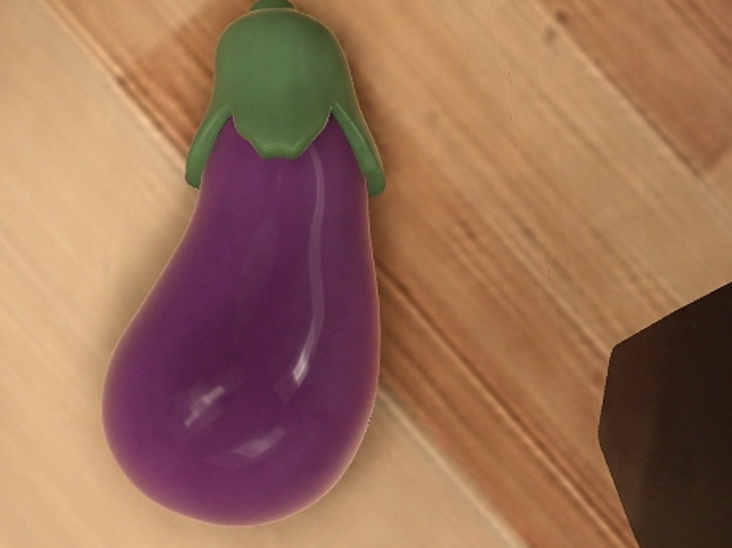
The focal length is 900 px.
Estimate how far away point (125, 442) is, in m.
0.13
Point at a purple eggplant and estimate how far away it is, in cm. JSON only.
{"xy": [276, 343], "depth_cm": 12.3}
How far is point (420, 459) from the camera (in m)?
0.14
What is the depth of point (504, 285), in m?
0.14
